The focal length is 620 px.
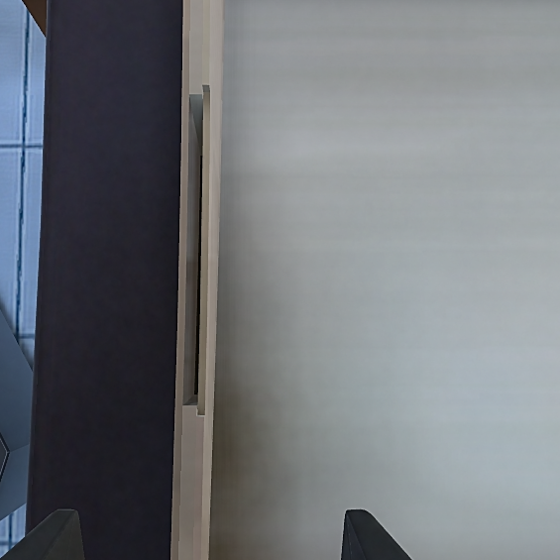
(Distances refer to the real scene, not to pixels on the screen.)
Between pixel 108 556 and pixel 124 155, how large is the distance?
0.12 metres

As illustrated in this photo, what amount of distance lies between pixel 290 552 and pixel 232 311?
7.2 cm

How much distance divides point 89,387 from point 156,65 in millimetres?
104

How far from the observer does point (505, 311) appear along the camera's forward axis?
19.3 centimetres

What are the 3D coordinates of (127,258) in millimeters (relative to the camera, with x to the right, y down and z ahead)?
(-48, -7, 190)

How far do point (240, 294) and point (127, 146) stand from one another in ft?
0.20

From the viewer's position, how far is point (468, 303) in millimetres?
193

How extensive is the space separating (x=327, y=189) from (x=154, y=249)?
0.06 meters

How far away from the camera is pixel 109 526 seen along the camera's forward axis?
0.588 ft

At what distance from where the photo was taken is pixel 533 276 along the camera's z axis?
0.640ft

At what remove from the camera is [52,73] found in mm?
197

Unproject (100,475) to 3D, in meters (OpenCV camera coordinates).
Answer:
(-0.053, 0.058, 0.181)

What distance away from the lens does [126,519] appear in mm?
180

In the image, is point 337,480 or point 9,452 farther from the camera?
point 9,452

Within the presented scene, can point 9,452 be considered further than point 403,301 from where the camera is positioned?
Yes

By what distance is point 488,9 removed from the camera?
0.20 metres

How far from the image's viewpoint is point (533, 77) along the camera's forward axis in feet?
0.67

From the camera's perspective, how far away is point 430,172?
197mm

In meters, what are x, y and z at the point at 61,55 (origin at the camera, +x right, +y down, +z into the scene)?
(-0.071, -0.073, 0.196)

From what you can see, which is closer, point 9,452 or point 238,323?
point 238,323

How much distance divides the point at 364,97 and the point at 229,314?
0.08 meters
